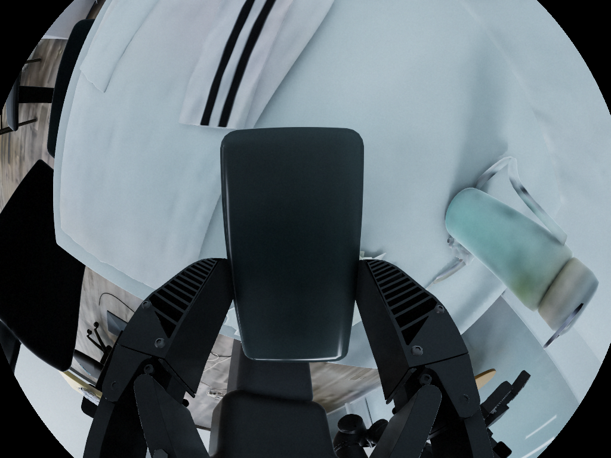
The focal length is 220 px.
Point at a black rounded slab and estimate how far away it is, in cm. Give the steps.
Position in the image: (311, 216)
Edge pixels: (225, 244), (360, 244)
Size in pixels = 360 - 225 = 135 px
Real size ≈ 6.2 cm
Depth = focal length * real size / size in pixels = 220 * 6.2 / 135 = 10.1 cm
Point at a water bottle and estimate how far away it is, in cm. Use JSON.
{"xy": [484, 229], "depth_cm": 19.4}
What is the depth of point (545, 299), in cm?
11.1
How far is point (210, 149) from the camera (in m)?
0.19
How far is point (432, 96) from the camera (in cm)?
19.2
